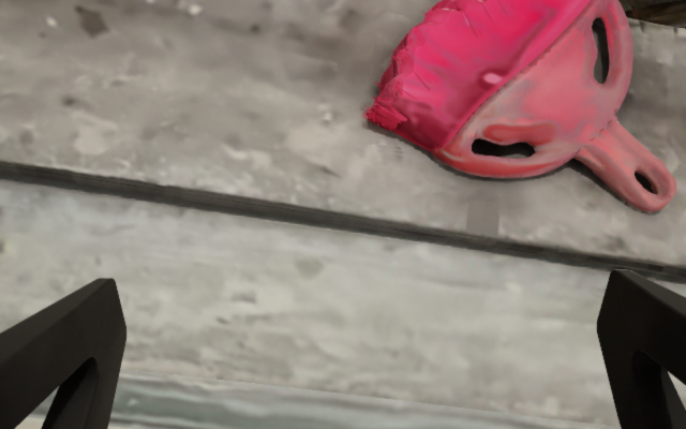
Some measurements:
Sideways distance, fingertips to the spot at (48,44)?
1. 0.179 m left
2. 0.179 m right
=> 1. 0.179 m left
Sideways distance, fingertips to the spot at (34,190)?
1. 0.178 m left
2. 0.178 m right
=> 1. 0.178 m left
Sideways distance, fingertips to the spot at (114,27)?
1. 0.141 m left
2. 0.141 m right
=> 1. 0.141 m left
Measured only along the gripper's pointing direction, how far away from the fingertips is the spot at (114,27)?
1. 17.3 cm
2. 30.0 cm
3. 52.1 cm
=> 2. 30.0 cm
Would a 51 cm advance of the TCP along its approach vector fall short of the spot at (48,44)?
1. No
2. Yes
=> 1. No
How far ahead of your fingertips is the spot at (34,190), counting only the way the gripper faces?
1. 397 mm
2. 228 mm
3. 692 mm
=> 2. 228 mm
